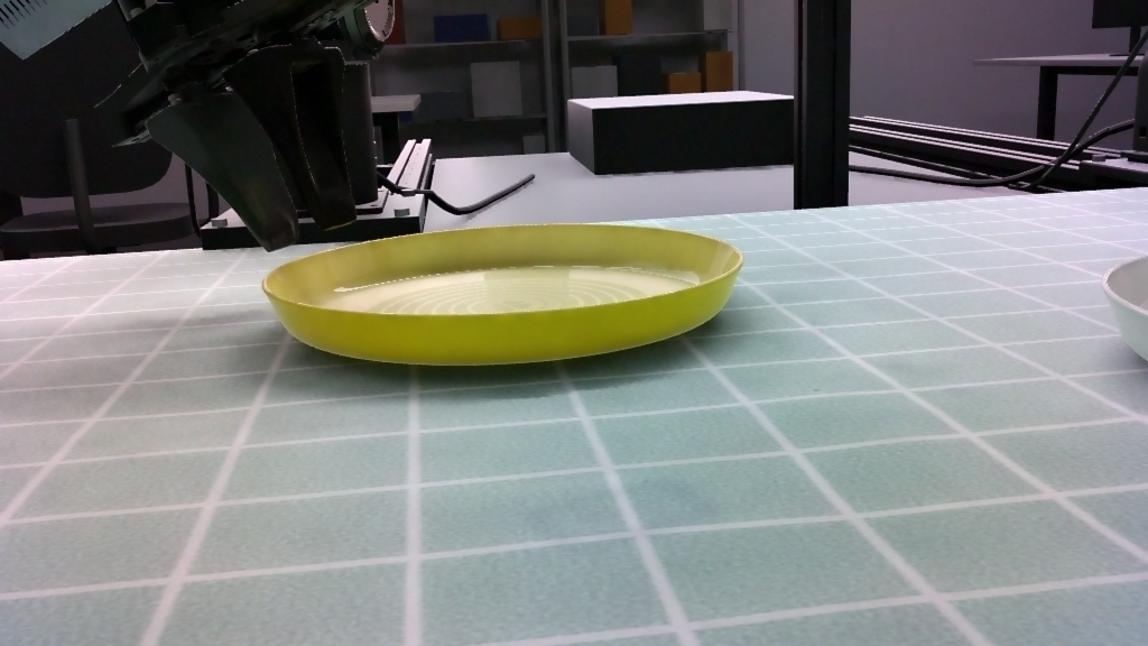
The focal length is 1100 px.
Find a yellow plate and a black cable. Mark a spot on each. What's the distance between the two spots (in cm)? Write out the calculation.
Yellow plate: pixel (431, 302), depth ≈ 44.6 cm
Black cable: pixel (494, 197), depth ≈ 96.5 cm
Gap in the image plane ≈ 10.2 cm
Depth gap = 96.5 − 44.6 = 51.9 cm
Total distance = √(gap in the image plane² + depth gap²) = √(10.2² + 51.9²) = 52.9 cm
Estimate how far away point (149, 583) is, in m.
0.219
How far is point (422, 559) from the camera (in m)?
0.226
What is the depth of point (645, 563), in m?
0.218
